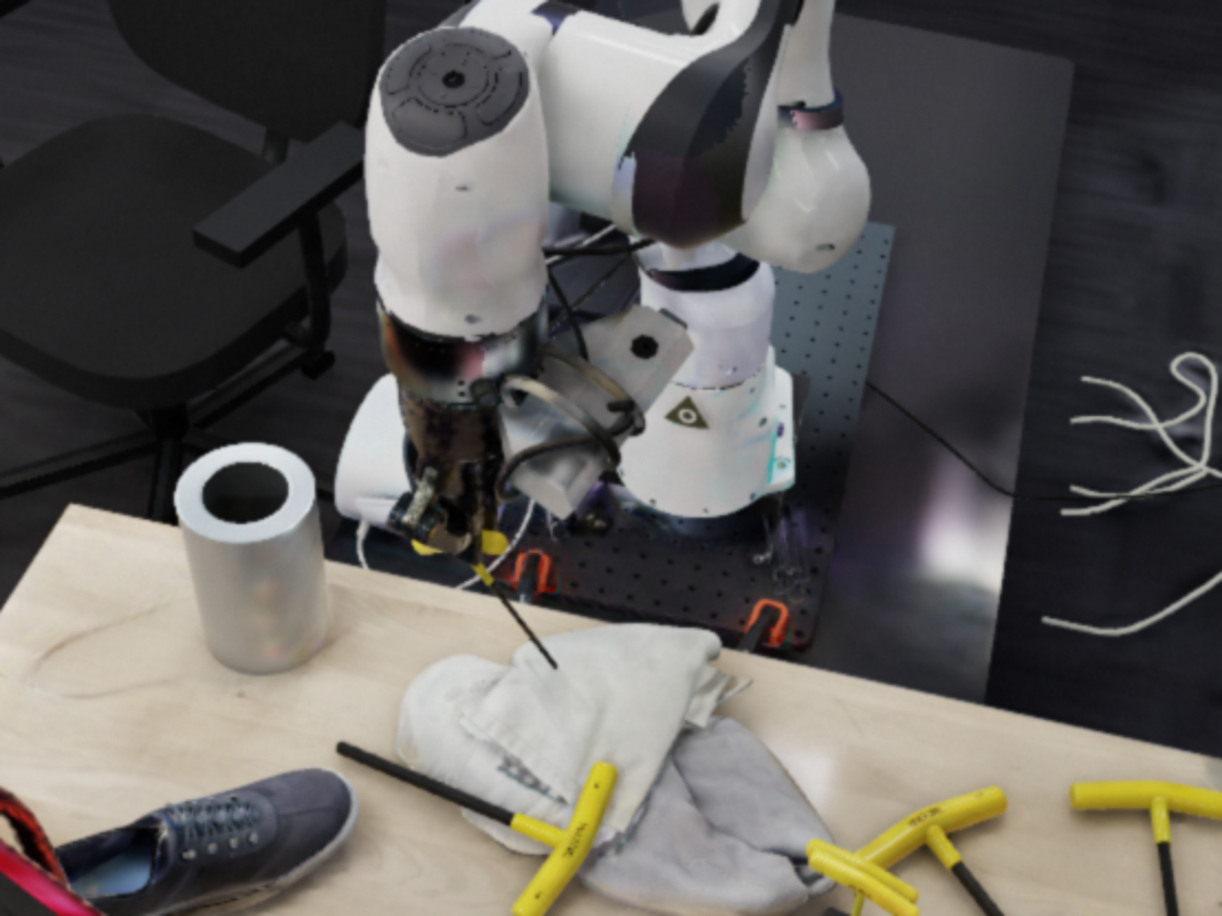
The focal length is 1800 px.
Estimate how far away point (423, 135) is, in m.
0.80
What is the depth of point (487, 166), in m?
0.81
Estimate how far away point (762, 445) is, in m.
1.58
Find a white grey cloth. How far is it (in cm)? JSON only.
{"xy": [492, 749], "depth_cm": 130.8}
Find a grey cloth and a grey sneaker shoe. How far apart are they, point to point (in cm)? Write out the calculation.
Grey cloth: pixel (725, 795), depth ≈ 129.4 cm
Grey sneaker shoe: pixel (161, 859), depth ≈ 118.9 cm
Gap across the image ≈ 37.9 cm
Depth gap = 129.4 - 118.9 = 10.5 cm
Total distance = sqrt(gap across the image^2 + depth gap^2) = sqrt(37.9^2 + 10.5^2) = 39.3 cm
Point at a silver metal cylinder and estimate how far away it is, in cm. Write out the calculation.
Position in the image: (271, 593)
Opposite edges: (237, 445), (275, 673)
Span in pixels = sqrt((275 - 237)^2 + (673 - 445)^2) = 231 px
Actual span ≈ 18.0 cm
Depth = focal length * actual span / span in pixels = 1800 * 18.0 / 231 = 140.3 cm
